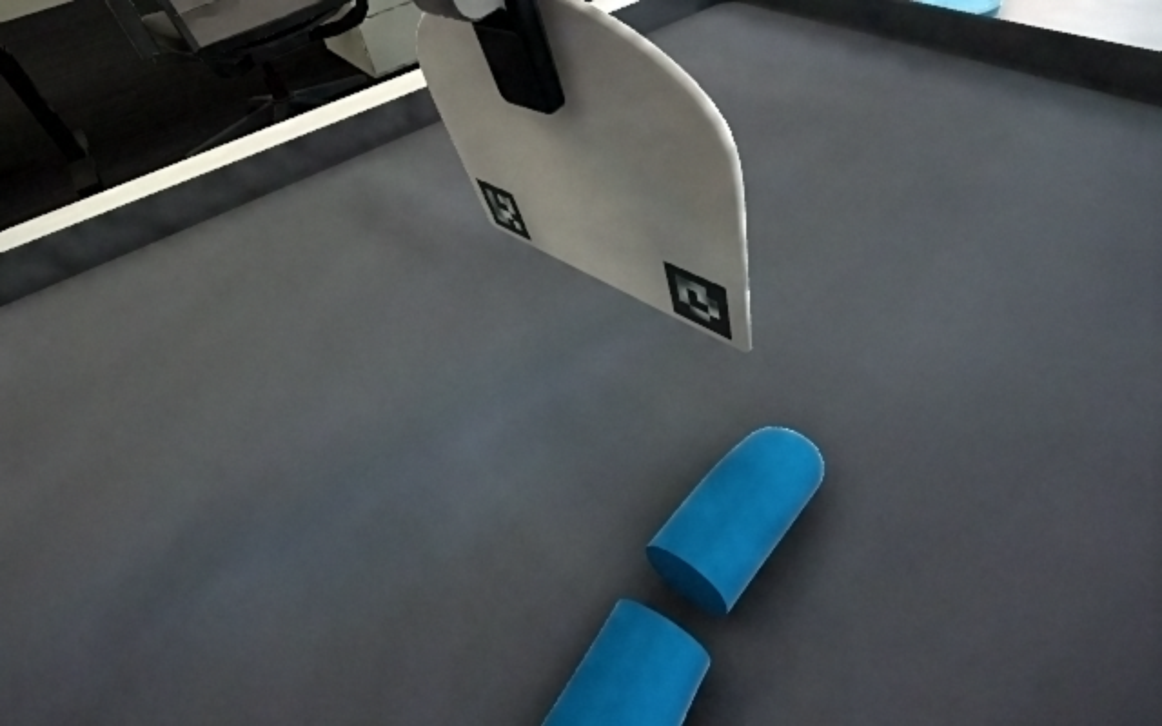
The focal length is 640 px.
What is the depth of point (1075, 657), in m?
0.16
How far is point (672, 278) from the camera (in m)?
0.18
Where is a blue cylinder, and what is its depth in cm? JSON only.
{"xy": [716, 545], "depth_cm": 17.2}
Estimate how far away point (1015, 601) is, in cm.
17.3
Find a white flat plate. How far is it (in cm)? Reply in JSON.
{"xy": [661, 224], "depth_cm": 16.3}
